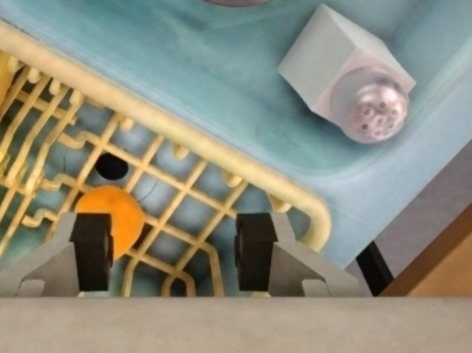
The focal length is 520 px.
Q1. Vertically, in the tool's frame, how far is it from the tool tip's line to the white salt shaker, in cm?
A1. Up: 3.5 centimeters

Q2. What planar nudge makes the fingers point straight at pixel (x=261, y=74), in cm?
A2. Right: 4.2 centimeters and up: 1.3 centimeters

Q3. The white salt shaker — left of the gripper or not? (yes/no)
A3. No

Q4. Quick check: fingertips to the white salt shaker, along the approach axis, how far, in cm?
A4. 7.5 centimeters

Q5. if the hand moves 30 centimeters straight ahead, does it still fall short of pixel (x=261, y=74)
(yes/no)
A5. No

